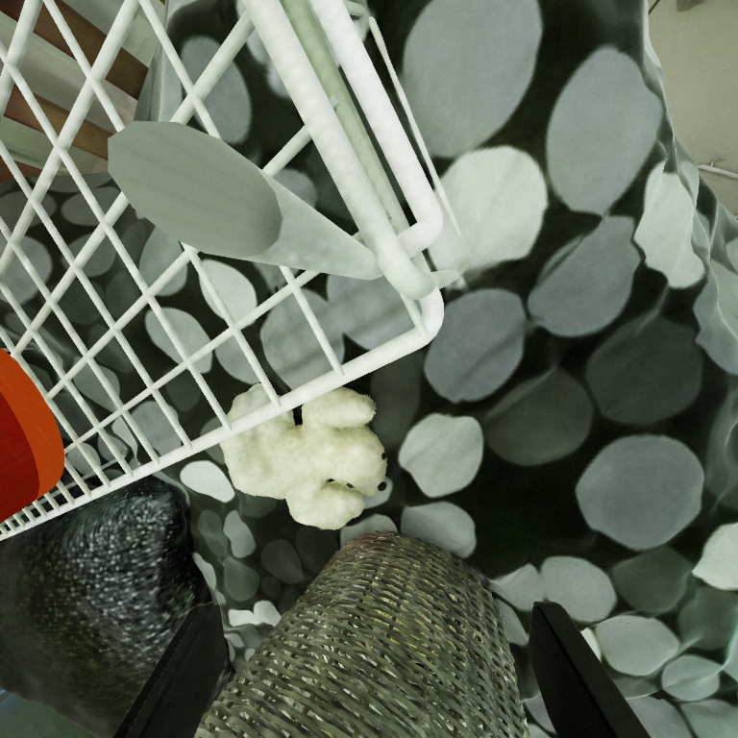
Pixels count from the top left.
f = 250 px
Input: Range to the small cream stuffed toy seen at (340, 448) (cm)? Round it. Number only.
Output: 22
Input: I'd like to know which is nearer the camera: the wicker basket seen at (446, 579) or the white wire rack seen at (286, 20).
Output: white wire rack
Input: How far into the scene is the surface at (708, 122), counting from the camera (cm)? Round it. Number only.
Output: 63
